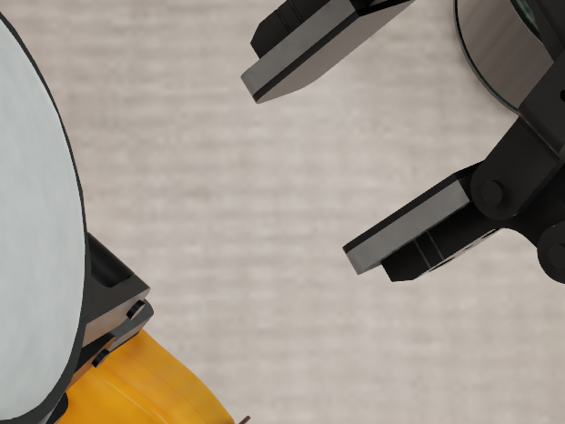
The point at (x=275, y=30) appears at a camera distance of 56.0 cm.
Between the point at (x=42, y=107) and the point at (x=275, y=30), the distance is 18.8 cm.
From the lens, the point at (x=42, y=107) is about 37.6 cm away.
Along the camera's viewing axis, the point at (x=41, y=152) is 37.0 cm out.
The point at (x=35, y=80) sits 38.0 cm from the camera.
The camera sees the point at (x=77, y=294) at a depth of 38.0 cm.
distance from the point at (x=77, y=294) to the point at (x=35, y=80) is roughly 3.1 cm
